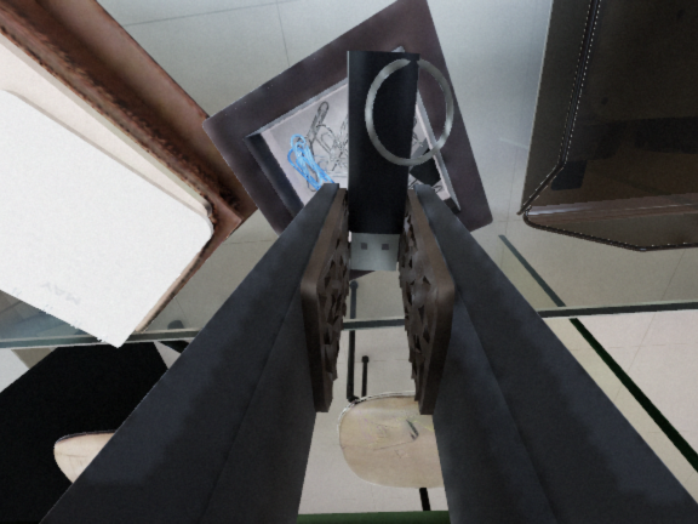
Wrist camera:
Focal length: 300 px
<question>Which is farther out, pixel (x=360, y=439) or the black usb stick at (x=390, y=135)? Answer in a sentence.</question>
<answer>Pixel (x=360, y=439) is further.</answer>
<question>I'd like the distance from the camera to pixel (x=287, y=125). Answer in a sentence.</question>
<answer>Its depth is about 12.9 cm.</answer>
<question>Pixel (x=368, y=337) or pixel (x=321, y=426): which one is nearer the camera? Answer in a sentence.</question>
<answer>Pixel (x=368, y=337) is closest.</answer>
